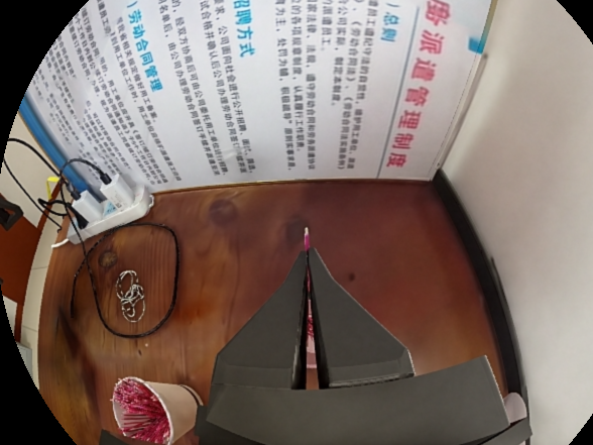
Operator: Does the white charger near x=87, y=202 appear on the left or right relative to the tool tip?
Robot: left
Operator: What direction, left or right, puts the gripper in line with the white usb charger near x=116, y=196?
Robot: left
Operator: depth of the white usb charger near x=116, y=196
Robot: ~23.9 centimetres
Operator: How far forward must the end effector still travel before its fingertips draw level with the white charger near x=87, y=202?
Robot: ~14.0 centimetres
